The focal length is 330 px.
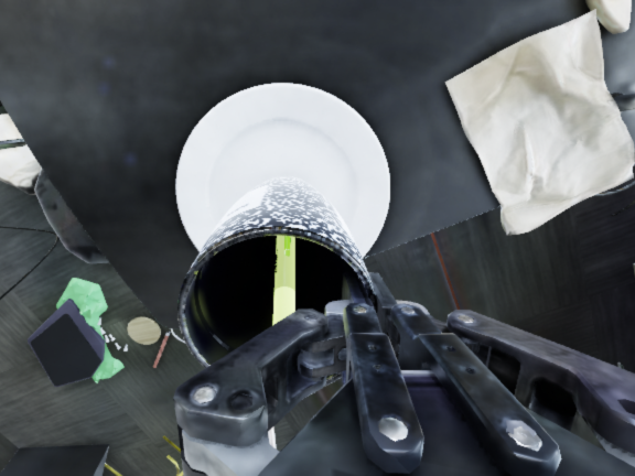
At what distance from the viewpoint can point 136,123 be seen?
270mm

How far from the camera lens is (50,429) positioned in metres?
1.36

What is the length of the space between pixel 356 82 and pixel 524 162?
0.16 m

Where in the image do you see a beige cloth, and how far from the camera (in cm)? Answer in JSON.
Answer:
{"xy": [557, 141], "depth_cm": 30.2}

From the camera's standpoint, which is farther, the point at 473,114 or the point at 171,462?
the point at 171,462

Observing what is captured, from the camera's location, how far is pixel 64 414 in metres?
1.33

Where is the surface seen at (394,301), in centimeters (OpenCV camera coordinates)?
(3.0, 2.6, 13.9)

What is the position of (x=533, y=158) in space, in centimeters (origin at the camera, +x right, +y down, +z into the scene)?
(17.8, -6.7, 29.8)

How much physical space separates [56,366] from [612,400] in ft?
5.33

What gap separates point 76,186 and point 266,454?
1.036 ft

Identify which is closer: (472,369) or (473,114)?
(472,369)

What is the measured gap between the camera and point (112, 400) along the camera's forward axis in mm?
1317

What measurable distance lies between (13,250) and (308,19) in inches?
51.43

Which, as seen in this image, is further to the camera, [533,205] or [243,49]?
[533,205]

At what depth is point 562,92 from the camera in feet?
0.90

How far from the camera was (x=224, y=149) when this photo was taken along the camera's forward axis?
279 mm

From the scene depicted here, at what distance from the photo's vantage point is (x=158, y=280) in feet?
1.08

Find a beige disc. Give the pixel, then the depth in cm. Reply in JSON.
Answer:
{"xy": [146, 325], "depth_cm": 116.8}

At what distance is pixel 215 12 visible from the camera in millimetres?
245
